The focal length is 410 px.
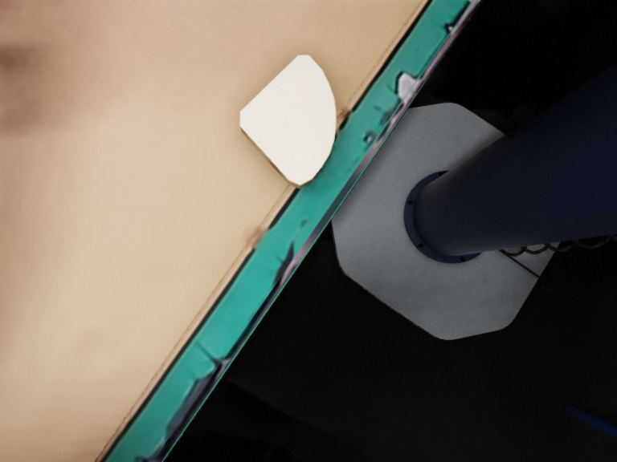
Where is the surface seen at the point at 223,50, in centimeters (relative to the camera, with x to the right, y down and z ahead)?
(-4.4, -9.5, 21.7)

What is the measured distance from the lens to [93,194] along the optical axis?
8.01 inches

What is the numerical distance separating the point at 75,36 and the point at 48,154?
63mm

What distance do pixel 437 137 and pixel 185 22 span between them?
2.770 feet

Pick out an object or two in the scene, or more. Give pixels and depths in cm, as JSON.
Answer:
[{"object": "wedge block", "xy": [280, 128], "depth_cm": 20.1}]

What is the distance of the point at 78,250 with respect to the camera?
0.656ft

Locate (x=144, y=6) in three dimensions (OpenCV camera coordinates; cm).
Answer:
(-8.6, -11.8, 21.7)

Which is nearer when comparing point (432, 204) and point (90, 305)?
point (90, 305)

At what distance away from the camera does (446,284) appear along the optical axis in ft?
3.053

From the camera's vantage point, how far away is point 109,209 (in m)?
0.203

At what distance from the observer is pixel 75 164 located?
0.671 feet

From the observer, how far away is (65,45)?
21.1 cm

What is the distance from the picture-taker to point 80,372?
0.194 m

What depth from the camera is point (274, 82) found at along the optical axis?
20.3 cm

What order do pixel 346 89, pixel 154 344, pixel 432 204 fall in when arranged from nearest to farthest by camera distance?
pixel 154 344, pixel 346 89, pixel 432 204

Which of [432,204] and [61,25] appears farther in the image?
[432,204]

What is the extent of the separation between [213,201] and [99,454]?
5.03 inches

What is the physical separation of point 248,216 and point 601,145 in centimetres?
35.9
